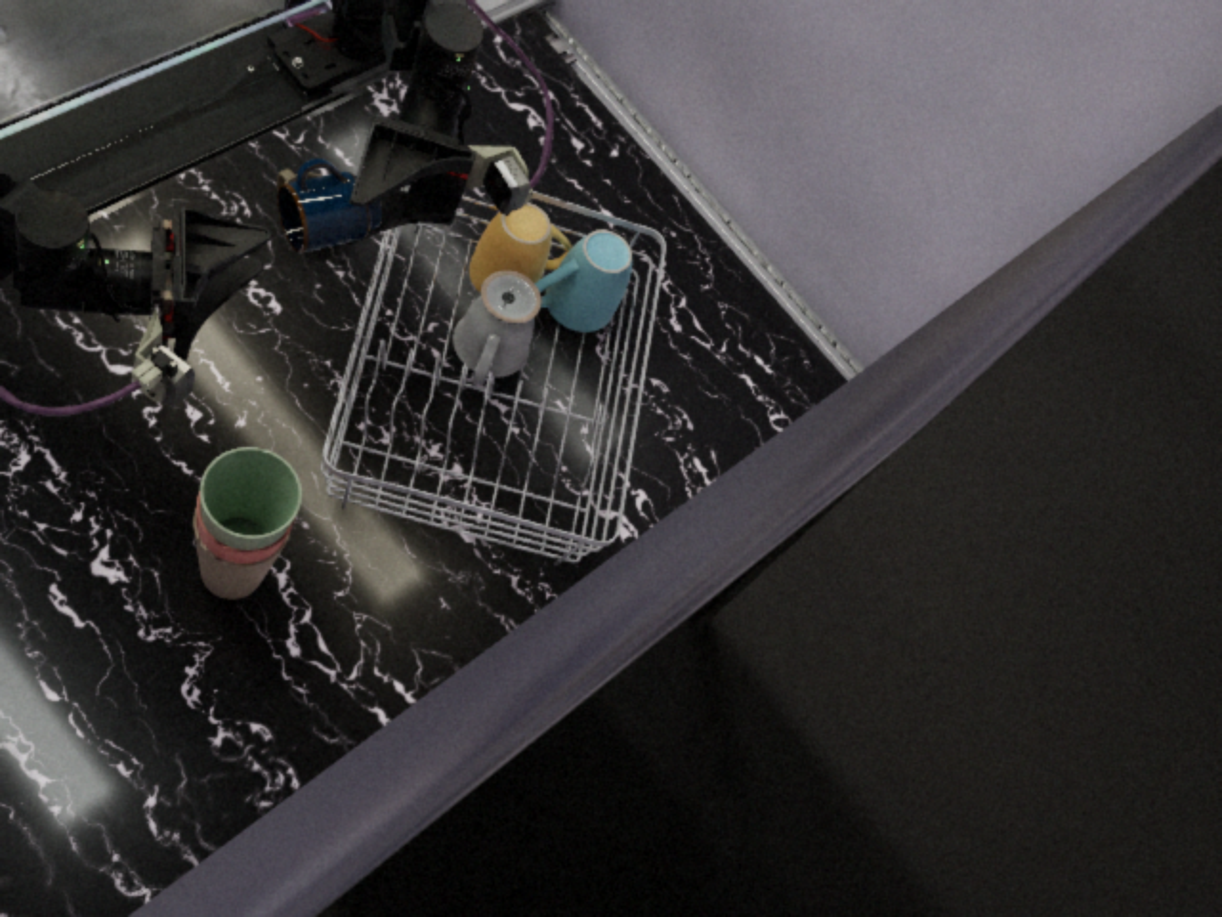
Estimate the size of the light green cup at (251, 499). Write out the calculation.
Physical span ≈ 9.2 cm
Edges: (251, 447), (251, 549)
Span in the image = 549 - 447 = 102 px
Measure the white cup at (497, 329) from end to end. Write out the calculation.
Physical span ≈ 12.6 cm
Edges: (472, 381), (524, 276)
Span in the image = √((524 - 472)² + (381 - 276)²) = 117 px
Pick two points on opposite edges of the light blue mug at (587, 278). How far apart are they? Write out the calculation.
Physical span ≈ 8.5 cm
Edges: (565, 256), (616, 309)
Span in the image = √((616 - 565)² + (309 - 256)²) = 74 px
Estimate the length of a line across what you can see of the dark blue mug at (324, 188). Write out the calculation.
Physical span ≈ 8.0 cm
Edges: (317, 158), (338, 244)
Span in the image = √((338 - 317)² + (244 - 158)²) = 89 px
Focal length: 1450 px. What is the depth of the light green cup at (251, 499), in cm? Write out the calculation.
Depth = focal length × physical span / span in the image = 1450 × 9.2 / 102 = 130.8 cm
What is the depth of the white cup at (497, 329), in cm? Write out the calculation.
Depth = focal length × physical span / span in the image = 1450 × 12.6 / 117 = 156.2 cm
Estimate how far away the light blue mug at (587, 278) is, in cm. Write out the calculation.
Depth = focal length × physical span / span in the image = 1450 × 8.5 / 74 = 166.6 cm
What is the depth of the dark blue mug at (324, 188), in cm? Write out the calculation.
Depth = focal length × physical span / span in the image = 1450 × 8.0 / 89 = 130.3 cm
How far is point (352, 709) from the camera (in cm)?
142.5
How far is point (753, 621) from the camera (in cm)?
247.6
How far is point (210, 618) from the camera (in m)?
1.421
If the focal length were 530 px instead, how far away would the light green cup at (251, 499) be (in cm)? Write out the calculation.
Depth = focal length × physical span / span in the image = 530 × 9.2 / 102 = 47.8 cm
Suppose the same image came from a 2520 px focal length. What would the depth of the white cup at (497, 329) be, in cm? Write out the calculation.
Depth = focal length × physical span / span in the image = 2520 × 12.6 / 117 = 271.4 cm
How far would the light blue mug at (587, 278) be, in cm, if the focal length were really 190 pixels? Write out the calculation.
Depth = focal length × physical span / span in the image = 190 × 8.5 / 74 = 21.8 cm
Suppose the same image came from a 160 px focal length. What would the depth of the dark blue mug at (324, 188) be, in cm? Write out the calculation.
Depth = focal length × physical span / span in the image = 160 × 8.0 / 89 = 14.4 cm
